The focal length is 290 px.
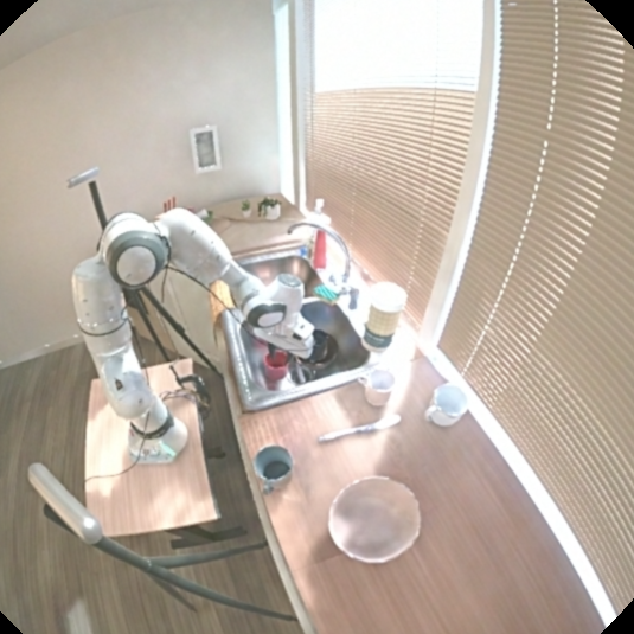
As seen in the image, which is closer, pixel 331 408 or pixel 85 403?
pixel 331 408

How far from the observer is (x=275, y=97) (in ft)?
5.507

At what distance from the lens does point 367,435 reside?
72.1cm

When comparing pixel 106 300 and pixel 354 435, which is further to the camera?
pixel 354 435

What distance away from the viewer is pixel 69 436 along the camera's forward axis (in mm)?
1458

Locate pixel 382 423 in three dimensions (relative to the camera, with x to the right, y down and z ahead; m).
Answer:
(0.178, 0.288, 0.742)

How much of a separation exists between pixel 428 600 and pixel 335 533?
0.278m

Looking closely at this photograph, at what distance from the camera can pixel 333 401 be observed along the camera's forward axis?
31.73 inches

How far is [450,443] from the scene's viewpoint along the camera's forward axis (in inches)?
27.06

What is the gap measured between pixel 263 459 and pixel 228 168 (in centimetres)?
199.4

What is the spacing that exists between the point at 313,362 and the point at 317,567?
0.732 meters

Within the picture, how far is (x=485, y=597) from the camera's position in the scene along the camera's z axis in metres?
0.357

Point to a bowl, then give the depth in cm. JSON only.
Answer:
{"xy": [370, 531], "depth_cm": 51.8}

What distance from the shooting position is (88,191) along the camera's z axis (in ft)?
5.002

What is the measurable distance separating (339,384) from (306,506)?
1.206 ft

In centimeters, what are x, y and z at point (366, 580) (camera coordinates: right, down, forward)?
(11.0, 55.9, 43.7)

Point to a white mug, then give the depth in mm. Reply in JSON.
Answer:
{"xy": [450, 399], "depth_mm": 767}

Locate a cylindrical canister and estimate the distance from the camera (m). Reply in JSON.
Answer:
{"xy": [379, 331], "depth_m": 0.877}

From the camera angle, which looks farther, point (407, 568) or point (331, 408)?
point (331, 408)

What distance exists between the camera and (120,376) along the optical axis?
525 mm
